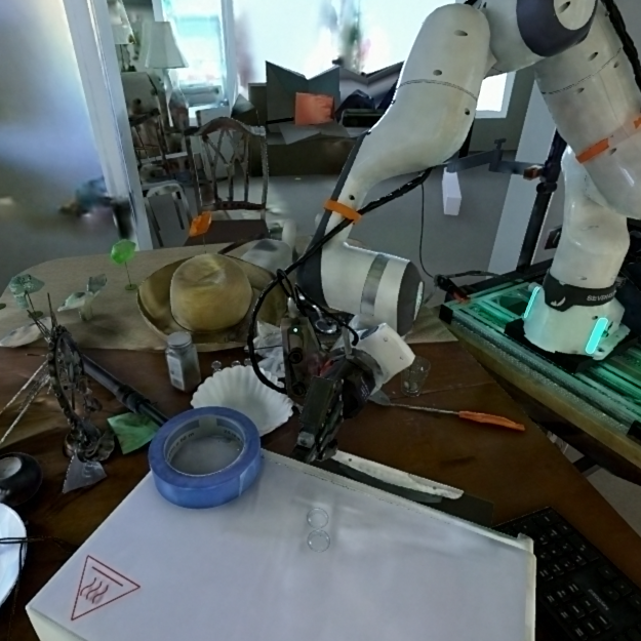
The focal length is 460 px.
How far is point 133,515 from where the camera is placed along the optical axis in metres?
0.393

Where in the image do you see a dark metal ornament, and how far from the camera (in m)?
(87, 443), 0.657 m

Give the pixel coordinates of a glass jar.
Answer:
[186, 362]

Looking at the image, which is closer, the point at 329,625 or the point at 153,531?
the point at 329,625

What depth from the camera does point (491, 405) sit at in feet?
2.765

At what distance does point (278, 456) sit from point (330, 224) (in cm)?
35.3

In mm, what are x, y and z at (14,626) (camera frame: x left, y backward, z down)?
(346, -488, 347)

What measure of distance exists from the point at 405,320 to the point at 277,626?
42.7cm

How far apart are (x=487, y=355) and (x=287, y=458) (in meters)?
0.720

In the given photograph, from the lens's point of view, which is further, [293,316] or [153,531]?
[293,316]

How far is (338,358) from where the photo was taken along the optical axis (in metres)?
0.628

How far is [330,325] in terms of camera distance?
1030 millimetres

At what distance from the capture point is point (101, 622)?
31.6cm

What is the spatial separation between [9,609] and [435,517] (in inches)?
19.69

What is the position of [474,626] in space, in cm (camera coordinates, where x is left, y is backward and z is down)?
(-11.0, -32.9, 21.9)

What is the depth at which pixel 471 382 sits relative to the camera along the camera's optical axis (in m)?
0.899

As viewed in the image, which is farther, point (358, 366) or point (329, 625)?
point (358, 366)

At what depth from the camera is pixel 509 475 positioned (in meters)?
0.708

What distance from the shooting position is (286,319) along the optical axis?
0.644m
